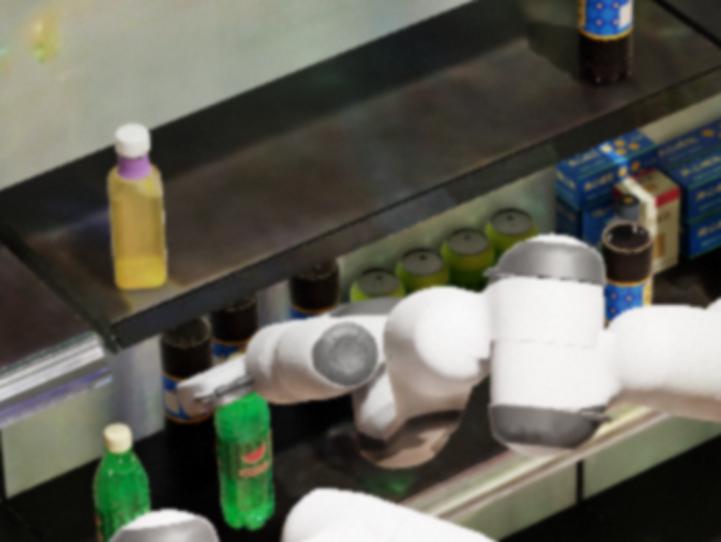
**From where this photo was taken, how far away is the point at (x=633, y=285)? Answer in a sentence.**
The camera is 4.73 m from the point at (x=633, y=285).

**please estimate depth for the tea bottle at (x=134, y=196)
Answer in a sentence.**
Its depth is about 4.15 m.

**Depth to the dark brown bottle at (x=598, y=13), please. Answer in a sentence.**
The depth is 4.46 m.

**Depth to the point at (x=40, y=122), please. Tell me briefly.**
Roughly 4.37 m from the viewpoint.

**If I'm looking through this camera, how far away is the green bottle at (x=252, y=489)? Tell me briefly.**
Depth: 4.49 m.

